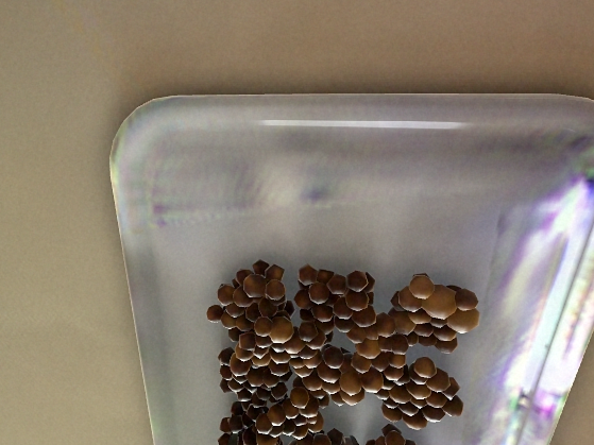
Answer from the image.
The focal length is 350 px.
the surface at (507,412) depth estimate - 124 millimetres
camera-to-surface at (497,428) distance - 127 millimetres
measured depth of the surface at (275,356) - 110 millimetres
